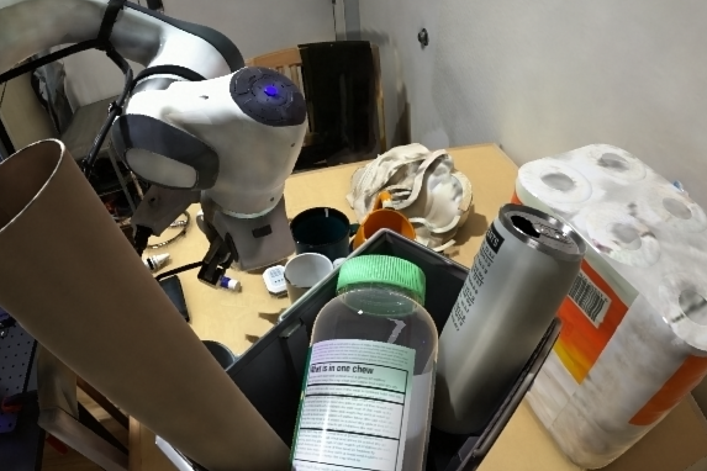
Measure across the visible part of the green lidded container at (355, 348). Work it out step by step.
Real size ≈ 7.5 cm
Edge pixels: (301, 395), (431, 417)
Apparent size = √((431 - 301)² + (417 - 395)²) = 132 px
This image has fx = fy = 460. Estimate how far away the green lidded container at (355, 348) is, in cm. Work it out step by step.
Distance = focal length × real size / apparent size = 460 × 7.5 / 132 = 26.1 cm
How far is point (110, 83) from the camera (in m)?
1.94
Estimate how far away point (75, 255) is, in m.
0.11
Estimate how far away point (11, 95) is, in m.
1.37
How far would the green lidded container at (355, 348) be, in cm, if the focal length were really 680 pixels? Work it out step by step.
Distance = focal length × real size / apparent size = 680 × 7.5 / 132 = 38.6 cm
